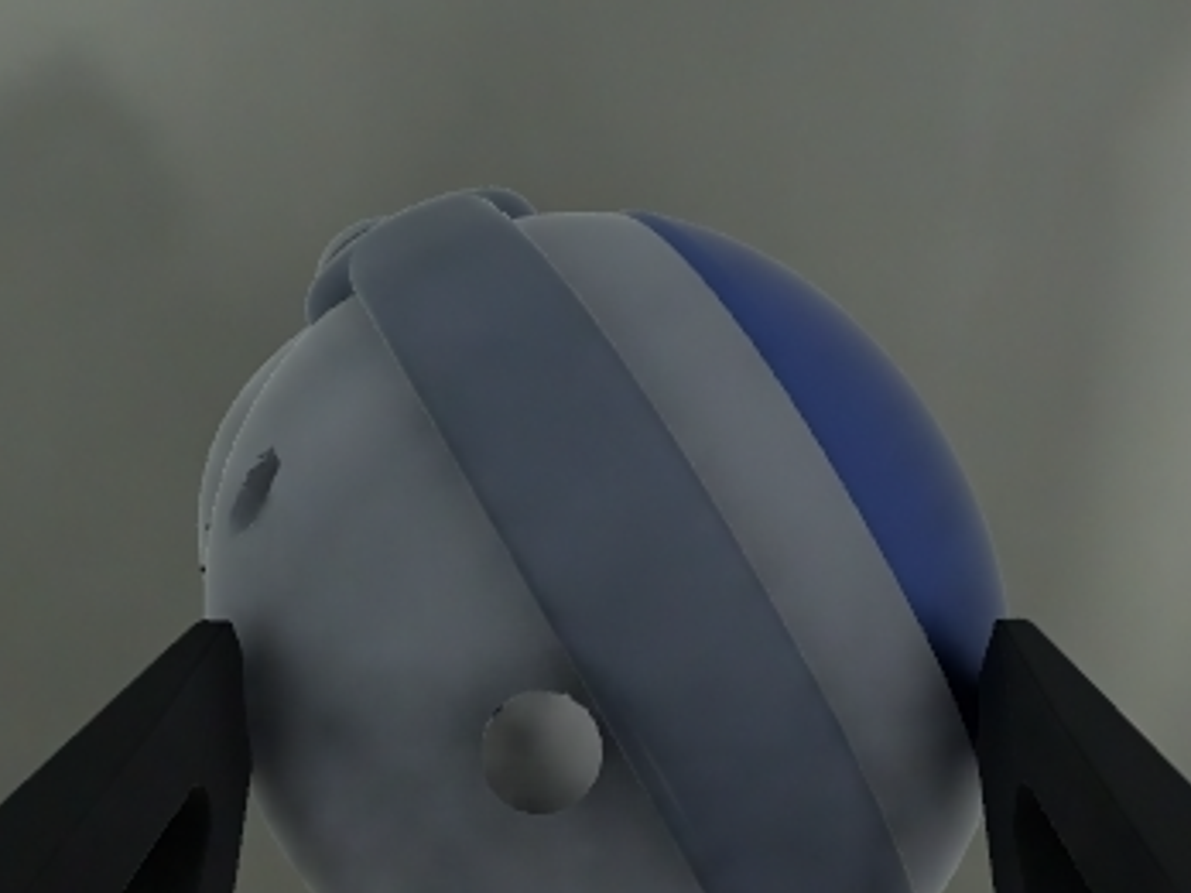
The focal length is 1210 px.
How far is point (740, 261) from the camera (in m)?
0.126
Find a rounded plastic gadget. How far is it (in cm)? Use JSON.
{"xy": [474, 638], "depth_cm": 10.4}
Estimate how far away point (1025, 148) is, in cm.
28.9
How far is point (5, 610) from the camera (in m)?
0.285
